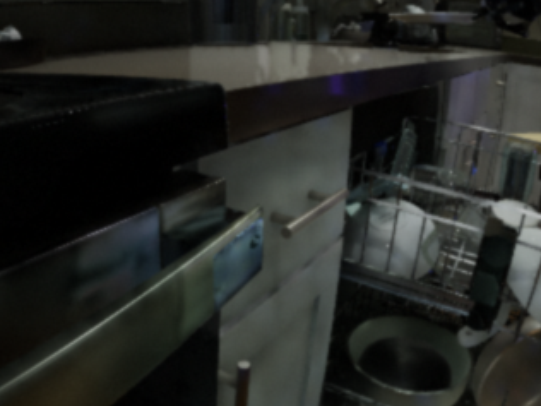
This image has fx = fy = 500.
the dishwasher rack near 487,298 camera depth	61.5 cm
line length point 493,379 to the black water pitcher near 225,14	97.8 cm
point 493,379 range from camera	95.4 cm
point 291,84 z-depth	42.3 cm
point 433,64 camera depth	86.5 cm
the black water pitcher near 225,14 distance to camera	106.3 cm
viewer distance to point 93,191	22.1 cm
